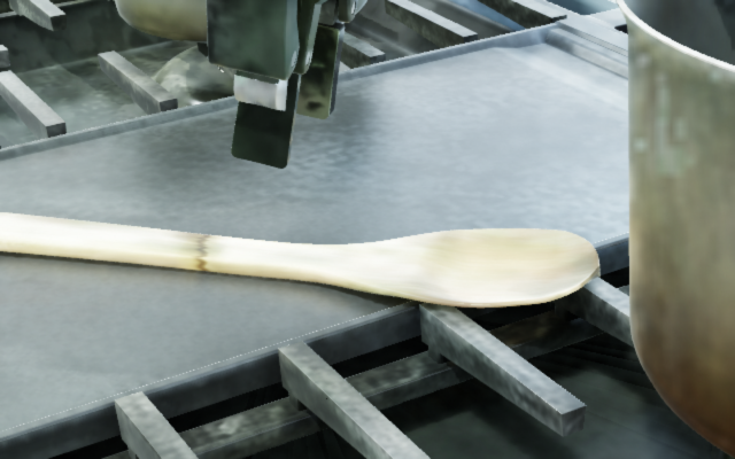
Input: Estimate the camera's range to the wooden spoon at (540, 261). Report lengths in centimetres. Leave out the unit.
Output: 53.4
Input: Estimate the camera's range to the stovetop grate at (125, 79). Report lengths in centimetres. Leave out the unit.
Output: 73.7
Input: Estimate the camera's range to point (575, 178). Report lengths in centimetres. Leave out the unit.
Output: 61.9
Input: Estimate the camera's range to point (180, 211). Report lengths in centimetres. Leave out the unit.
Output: 60.0
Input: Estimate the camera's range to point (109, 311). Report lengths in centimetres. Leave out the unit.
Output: 52.5
